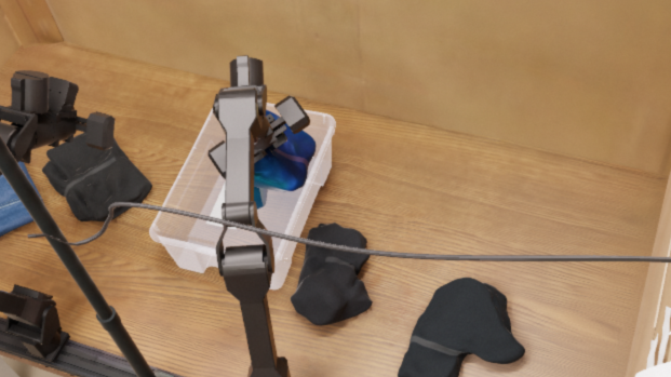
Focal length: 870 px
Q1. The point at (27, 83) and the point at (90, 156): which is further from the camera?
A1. the point at (90, 156)

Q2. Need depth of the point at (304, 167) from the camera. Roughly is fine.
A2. 1.7 meters

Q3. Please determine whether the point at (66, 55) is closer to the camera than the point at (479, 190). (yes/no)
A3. no

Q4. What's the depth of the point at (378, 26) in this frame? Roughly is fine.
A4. 1.8 meters

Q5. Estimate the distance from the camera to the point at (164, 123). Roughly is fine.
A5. 2.1 meters

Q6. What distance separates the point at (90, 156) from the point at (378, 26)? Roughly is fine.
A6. 0.7 meters

